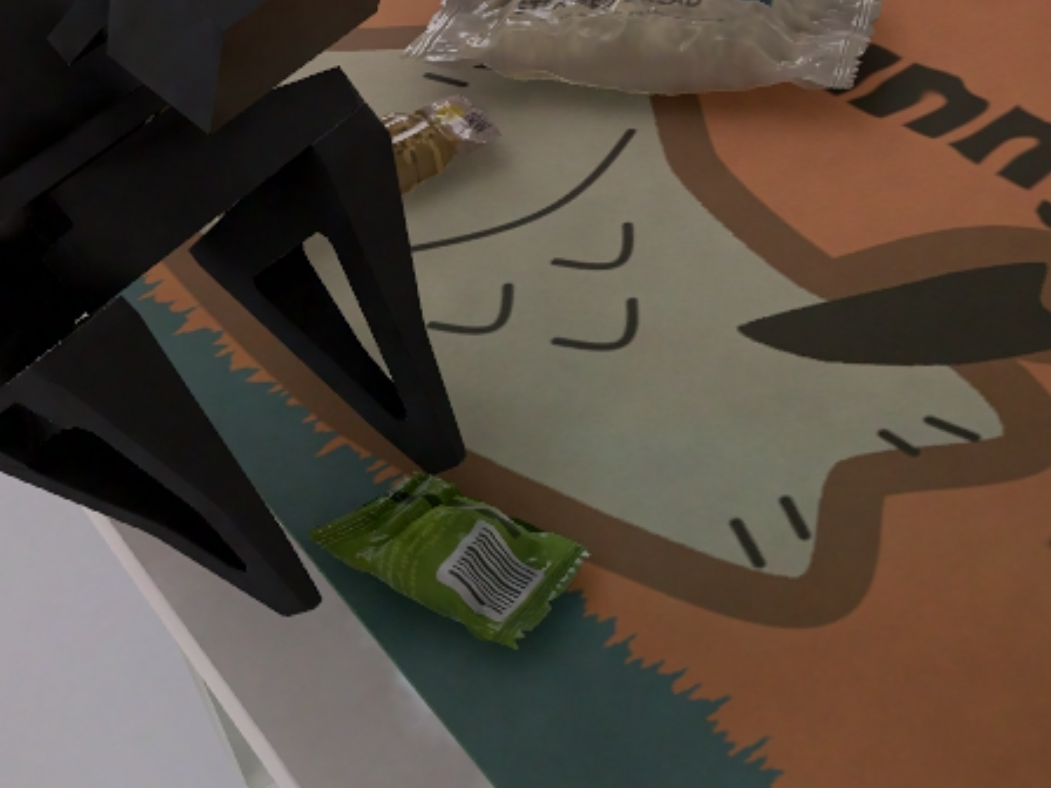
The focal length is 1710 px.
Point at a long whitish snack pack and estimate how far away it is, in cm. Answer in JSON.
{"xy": [749, 24], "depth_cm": 49.0}
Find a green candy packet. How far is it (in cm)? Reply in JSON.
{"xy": [493, 571], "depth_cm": 36.7}
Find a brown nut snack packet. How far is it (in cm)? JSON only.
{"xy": [421, 144], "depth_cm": 47.9}
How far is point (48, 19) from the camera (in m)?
0.318
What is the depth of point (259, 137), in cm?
33.7
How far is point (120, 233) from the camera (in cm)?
31.3
